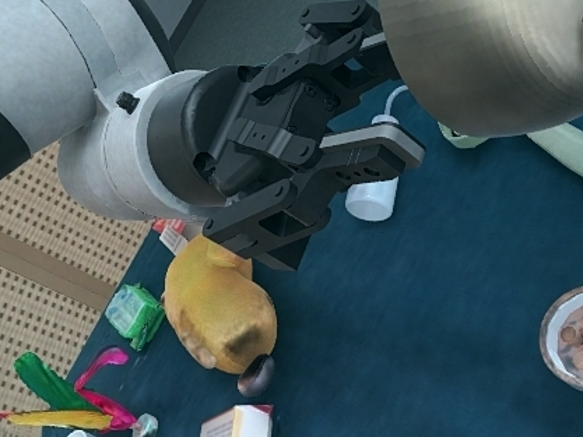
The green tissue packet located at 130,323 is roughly seventy millimetres across.
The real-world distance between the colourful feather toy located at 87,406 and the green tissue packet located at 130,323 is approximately one hundred forty millimetres.
